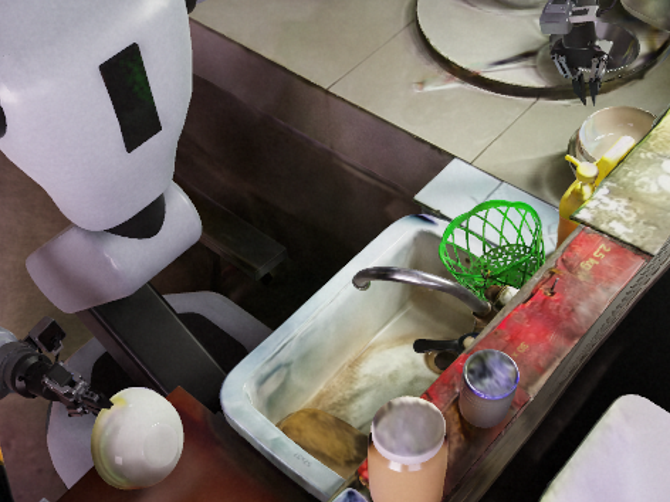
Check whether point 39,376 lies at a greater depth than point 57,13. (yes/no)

Yes

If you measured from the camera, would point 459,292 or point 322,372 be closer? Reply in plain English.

Depth-wise, of point 459,292 and point 322,372, the nearer is point 459,292.

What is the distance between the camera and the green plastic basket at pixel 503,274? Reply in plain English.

Along the camera's viewing axis, the green plastic basket at pixel 503,274 is 1.24 meters out.

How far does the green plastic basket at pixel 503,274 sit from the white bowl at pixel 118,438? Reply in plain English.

Measured in 3D, the distance from the white bowl at pixel 118,438 to the green plastic basket at pixel 503,274 is 0.57 meters.

